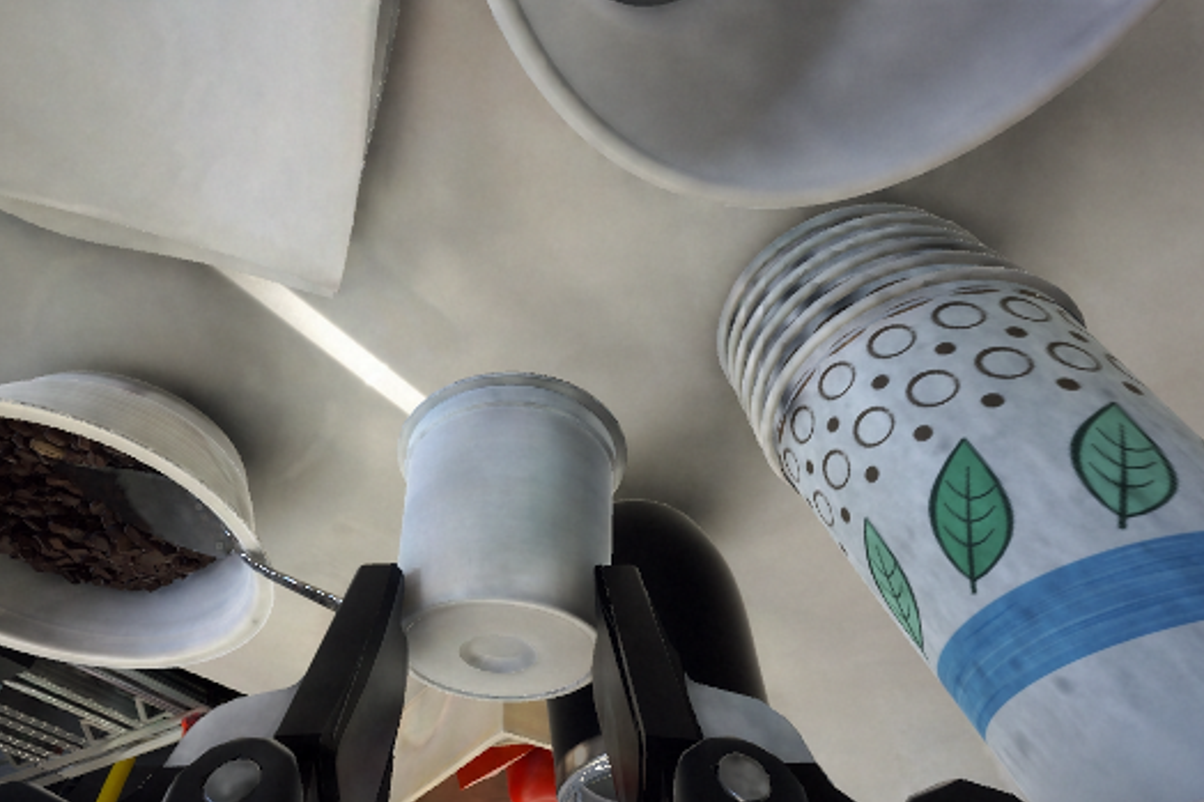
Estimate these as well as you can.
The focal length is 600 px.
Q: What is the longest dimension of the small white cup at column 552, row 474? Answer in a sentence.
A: Measured end to end, the small white cup at column 552, row 474 is approximately 6.2 cm.
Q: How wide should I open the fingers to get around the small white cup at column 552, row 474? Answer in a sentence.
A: In reality, the small white cup at column 552, row 474 is 3.8 cm wide.
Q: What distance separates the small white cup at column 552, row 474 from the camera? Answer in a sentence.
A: The distance between the lens and the small white cup at column 552, row 474 is 10.6 cm.
